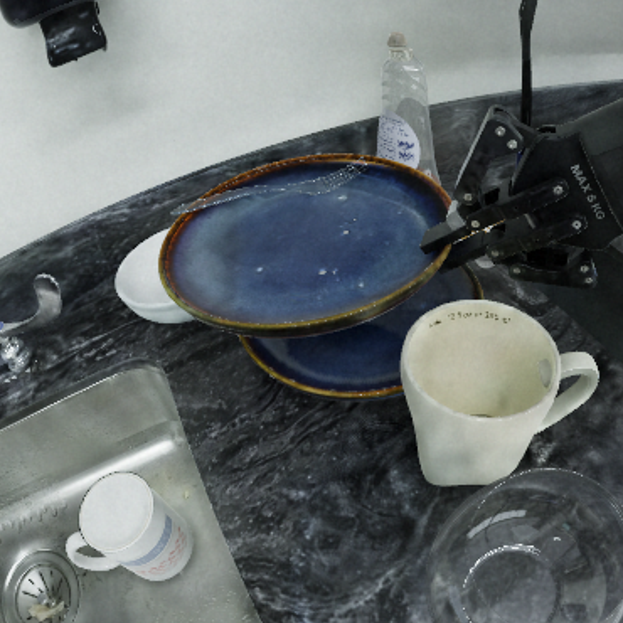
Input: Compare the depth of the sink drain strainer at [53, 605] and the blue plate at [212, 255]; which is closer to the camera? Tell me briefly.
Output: The blue plate, by the look of it.
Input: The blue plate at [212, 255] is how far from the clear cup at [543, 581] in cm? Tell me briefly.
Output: Looks like 33.0 centimeters.
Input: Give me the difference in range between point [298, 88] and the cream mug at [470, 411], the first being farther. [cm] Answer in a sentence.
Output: My estimate is 16.0 centimeters.
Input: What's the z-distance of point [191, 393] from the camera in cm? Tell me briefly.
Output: Estimated at 41.0 centimeters.
